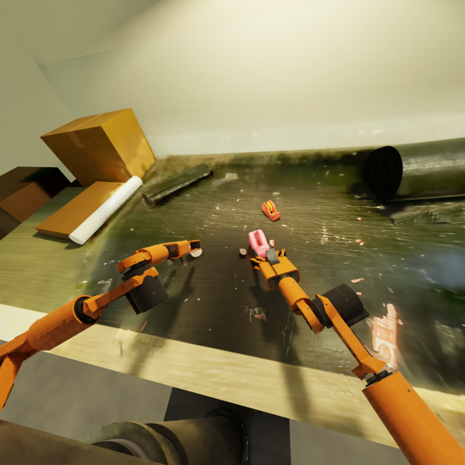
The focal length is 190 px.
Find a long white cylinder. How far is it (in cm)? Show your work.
Pixel: (120, 198)
Edges: (74, 241), (138, 177)
Apparent span = √((138 − 74)² + (241 − 177)²) = 91 px
Actual span ≈ 48.7 cm
Depth = focal length × actual span / apparent span = 190 × 48.7 / 91 = 101.7 cm
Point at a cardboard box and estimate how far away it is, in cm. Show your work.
Pixel: (115, 136)
Edges: (67, 169), (143, 131)
Apparent span = √((143 − 67)² + (169 − 131)²) = 85 px
Actual span ≈ 52.2 cm
Depth = focal length × actual span / apparent span = 190 × 52.2 / 85 = 116.7 cm
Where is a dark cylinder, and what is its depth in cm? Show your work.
Pixel: (389, 183)
Edges: (412, 143), (417, 199)
Apparent span = √((417 − 412)² + (199 − 143)²) = 56 px
Actual span ≈ 20.5 cm
Depth = focal length × actual span / apparent span = 190 × 20.5 / 56 = 69.6 cm
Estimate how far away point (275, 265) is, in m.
0.521
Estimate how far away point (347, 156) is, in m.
1.078
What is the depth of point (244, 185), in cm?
103.7
